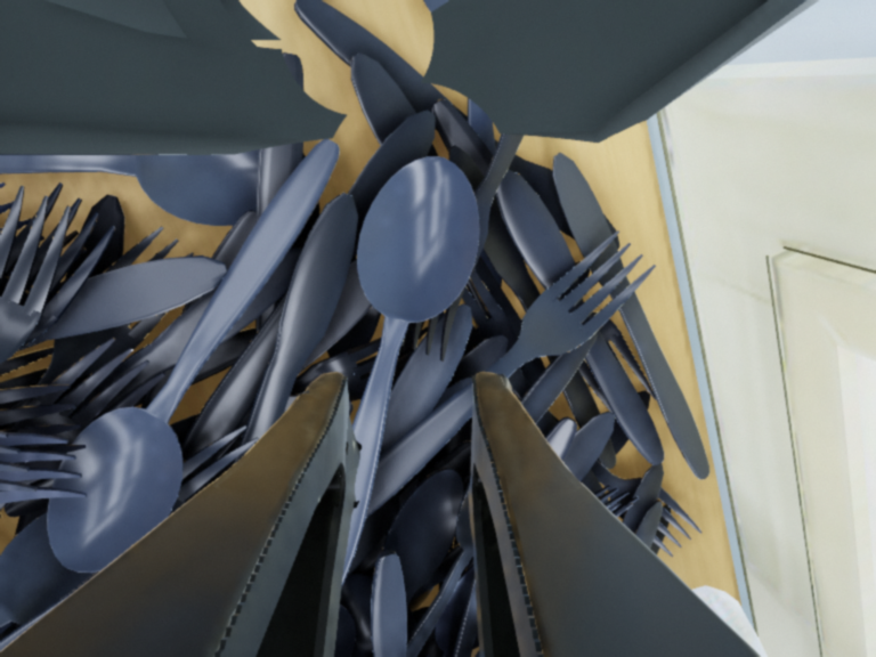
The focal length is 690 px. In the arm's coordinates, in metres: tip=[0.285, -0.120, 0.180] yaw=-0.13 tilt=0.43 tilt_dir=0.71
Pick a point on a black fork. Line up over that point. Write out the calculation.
Black fork: pixel (13, 338)
Spot straight below the gripper: (313, 251)
Offset right in the image ≈ -0.085 m
Offset up in the image ≈ -0.018 m
Image right, in the arm's axes = (cos(yaw), sin(yaw)) = (cos(-0.13), sin(-0.13)) = (0.992, -0.130)
Image up, in the arm's axes = (-sin(yaw), cos(yaw)) = (0.130, 0.992)
Move = offset right × image right + offset up × image up = -0.085 × (0.992, -0.130) + (-0.018) × (0.130, 0.992) = (-0.087, -0.007) m
New position = tip + move = (0.285, -0.120) + (-0.087, -0.007) = (0.198, -0.127) m
Distance to move = √((-0.087)² + (-0.007)²) = 0.087 m
Lined up already (within 0.02 m)? 0.087 ≥ 0.02, so no
